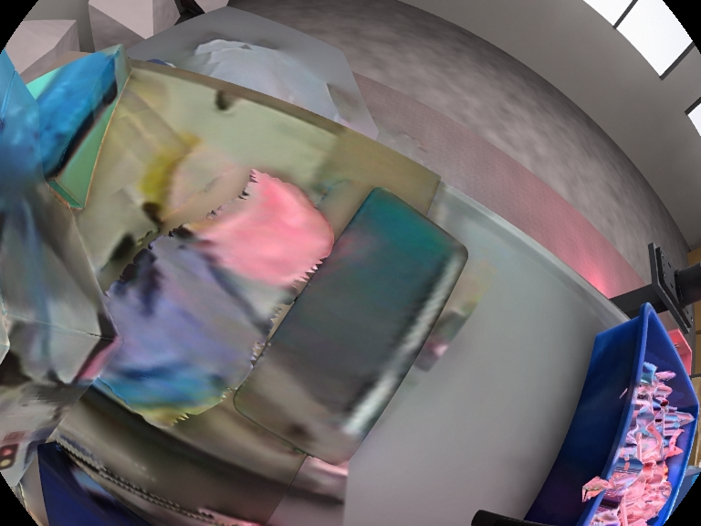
Operator: Out of the surface at x=126, y=95 and the smartphone at x=311, y=404, which one is the farther away? Reply in plain English.
Robot: The surface at x=126, y=95 is more distant.
Operator: Answer this for the image: the surface at x=225, y=226 closer to the camera than the surface at x=439, y=173?
Robot: Yes
Operator: From this vantage point, how far off is the surface at x=167, y=326 in inches? Reply in plain English.
Robot: 5.0 inches from the camera.
Operator: What distance is the surface at x=491, y=447 from the camera at in inches? Reply in plain English.
Robot: Its depth is about 5.7 inches.
Operator: For this image, determine the depth of the surface at x=587, y=266. Give it in inches. Reply in plain English.
Robot: Approximately 45.3 inches.
Operator: What distance is the surface at x=374, y=152 from the camera at in inches? Reply in plain English.
Robot: Depth: 8.1 inches.
Operator: Measure the straight-line distance from the surface at x=167, y=326 to the smartphone at x=311, y=404. Give it in inches. Reply in plain English.
Robot: Close to 3.5 inches.
